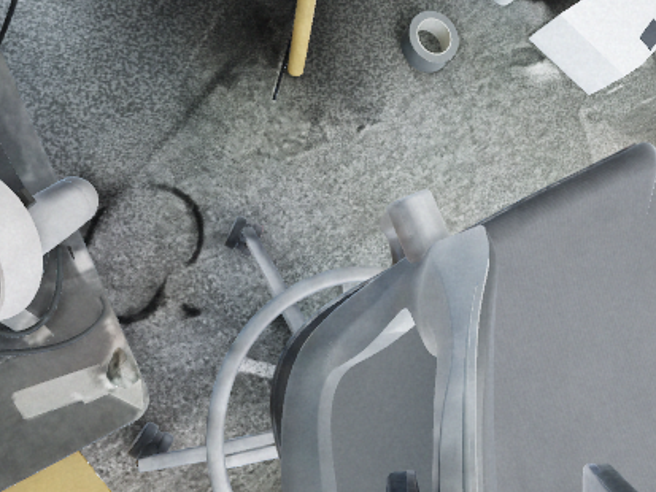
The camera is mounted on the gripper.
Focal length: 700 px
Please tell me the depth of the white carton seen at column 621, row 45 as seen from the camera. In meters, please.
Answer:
~1.51 m
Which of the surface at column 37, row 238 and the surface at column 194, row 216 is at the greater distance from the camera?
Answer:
The surface at column 194, row 216
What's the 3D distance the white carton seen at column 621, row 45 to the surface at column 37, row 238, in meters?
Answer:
~1.43 m
